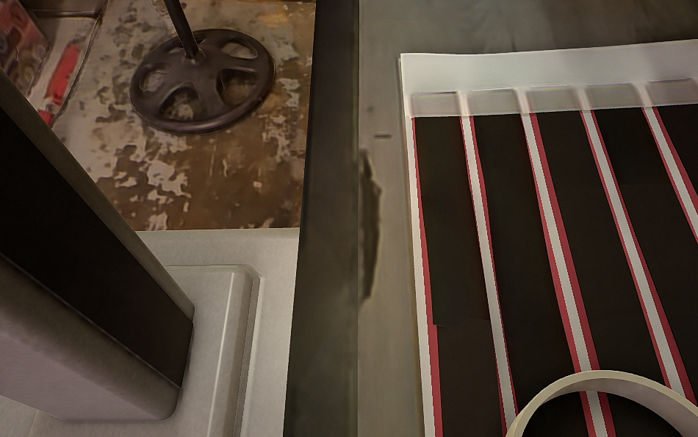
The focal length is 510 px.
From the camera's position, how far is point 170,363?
0.658m

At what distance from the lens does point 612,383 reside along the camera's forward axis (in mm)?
200

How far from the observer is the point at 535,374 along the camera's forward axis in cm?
21.8

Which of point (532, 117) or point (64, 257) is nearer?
point (532, 117)

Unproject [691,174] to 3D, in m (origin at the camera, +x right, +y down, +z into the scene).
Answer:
(0.179, -0.023, 0.267)

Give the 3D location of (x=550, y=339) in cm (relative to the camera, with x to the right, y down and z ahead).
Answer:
(8.9, 5.3, 22.5)

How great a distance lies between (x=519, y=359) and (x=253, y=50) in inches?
59.65

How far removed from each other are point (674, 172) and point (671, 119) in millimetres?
37

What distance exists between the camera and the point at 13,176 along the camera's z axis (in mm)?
388

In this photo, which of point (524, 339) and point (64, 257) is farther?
point (64, 257)

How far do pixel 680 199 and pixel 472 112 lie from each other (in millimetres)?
118

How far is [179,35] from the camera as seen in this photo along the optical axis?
54.80 inches

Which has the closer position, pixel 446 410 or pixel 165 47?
pixel 446 410

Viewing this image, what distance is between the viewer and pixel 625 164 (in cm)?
27.4

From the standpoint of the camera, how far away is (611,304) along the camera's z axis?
0.232 meters

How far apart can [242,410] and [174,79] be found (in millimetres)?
1068

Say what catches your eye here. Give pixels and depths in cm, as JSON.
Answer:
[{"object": "cream masking tape roll", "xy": [667, 399], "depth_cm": 19.2}, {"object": "stand fan", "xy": [215, 69], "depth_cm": 147.3}, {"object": "black strap", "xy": [512, 239], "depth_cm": 25.4}, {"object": "white sheet", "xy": [470, 94], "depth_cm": 30.9}]

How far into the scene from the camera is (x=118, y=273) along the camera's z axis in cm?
53.6
